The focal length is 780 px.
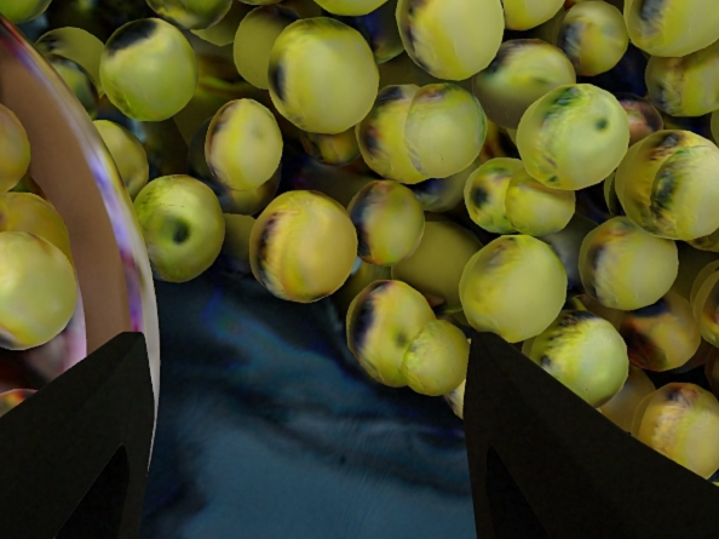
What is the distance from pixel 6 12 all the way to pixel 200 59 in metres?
0.065

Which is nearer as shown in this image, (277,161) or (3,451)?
(3,451)

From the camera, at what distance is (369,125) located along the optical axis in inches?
9.62

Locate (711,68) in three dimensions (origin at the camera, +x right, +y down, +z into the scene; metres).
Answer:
(0.112, -0.064, 0.254)

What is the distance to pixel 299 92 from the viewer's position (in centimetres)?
22.4

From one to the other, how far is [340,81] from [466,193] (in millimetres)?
59

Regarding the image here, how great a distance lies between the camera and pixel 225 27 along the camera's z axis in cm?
26.5

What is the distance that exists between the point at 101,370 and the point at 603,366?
18.8 cm

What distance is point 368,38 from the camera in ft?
0.807

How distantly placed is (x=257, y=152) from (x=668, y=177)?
0.392ft

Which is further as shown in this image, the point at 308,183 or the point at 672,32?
the point at 308,183

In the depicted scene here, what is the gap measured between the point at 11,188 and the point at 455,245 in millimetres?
139

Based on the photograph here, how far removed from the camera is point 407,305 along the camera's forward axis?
0.250 m

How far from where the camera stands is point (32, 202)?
203mm

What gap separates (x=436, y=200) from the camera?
271 mm

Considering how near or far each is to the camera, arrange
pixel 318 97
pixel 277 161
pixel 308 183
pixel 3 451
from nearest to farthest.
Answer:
pixel 3 451, pixel 318 97, pixel 277 161, pixel 308 183

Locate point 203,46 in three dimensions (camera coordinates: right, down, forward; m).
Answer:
(-0.055, -0.079, 0.274)

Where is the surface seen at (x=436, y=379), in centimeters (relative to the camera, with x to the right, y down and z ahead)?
(2.3, 3.4, 24.3)

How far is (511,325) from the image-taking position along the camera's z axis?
23.9 centimetres

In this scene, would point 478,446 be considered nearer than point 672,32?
Yes

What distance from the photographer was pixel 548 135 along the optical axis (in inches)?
8.79

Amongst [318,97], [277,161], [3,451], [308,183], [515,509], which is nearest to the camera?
[3,451]

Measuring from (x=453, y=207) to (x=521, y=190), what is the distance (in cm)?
3.9
